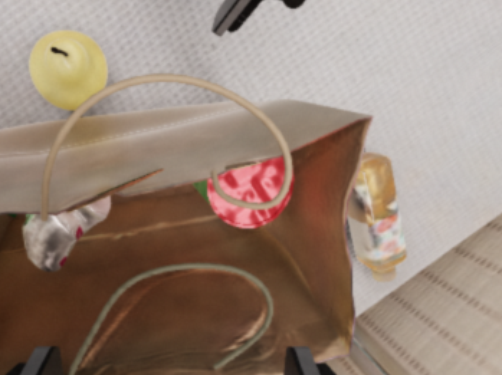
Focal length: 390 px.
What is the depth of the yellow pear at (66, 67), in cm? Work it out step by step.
Physical size ≈ 7.3 cm
Edge pixels: (37, 89), (97, 44)
Apparent size = √((97 - 37)² + (89 - 44)²) = 75 px
Depth = focal length · physical size / apparent size = 390 · 7.3 / 75 = 38.0 cm
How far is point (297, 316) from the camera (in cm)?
28.0
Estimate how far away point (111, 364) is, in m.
0.248
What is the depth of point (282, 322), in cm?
27.7
